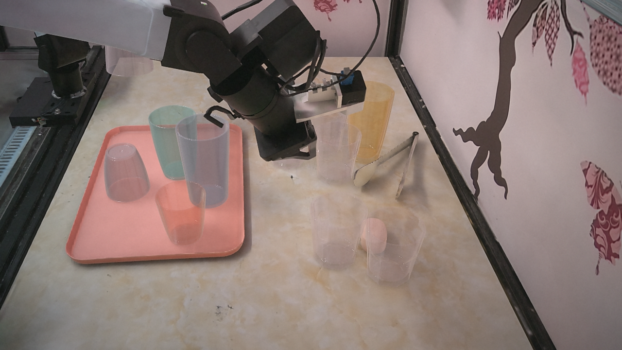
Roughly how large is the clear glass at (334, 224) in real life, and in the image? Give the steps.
Physical size ≈ 11.4 cm
Edges: (324, 267), (343, 192)
Size in the image = sqrt((343 - 324)^2 + (267 - 192)^2) = 77 px
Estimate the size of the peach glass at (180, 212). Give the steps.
Physical size ≈ 9.8 cm
Edges: (180, 180), (180, 245)
Size in the image = 245 - 180 = 65 px
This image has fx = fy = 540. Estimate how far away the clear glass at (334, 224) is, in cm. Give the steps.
Depth = focal length * physical size / size in the image = 540 * 11.4 / 77 = 79.9 cm
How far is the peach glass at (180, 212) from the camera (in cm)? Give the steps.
Depth = focal length * physical size / size in the image = 540 * 9.8 / 65 = 81.4 cm
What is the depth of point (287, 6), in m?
0.555
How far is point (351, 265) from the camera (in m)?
0.813
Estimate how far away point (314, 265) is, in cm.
80.9
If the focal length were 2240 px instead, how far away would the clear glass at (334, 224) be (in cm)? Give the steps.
Depth = focal length * physical size / size in the image = 2240 * 11.4 / 77 = 331.6 cm
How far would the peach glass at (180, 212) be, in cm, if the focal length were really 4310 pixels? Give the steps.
Depth = focal length * physical size / size in the image = 4310 * 9.8 / 65 = 649.8 cm
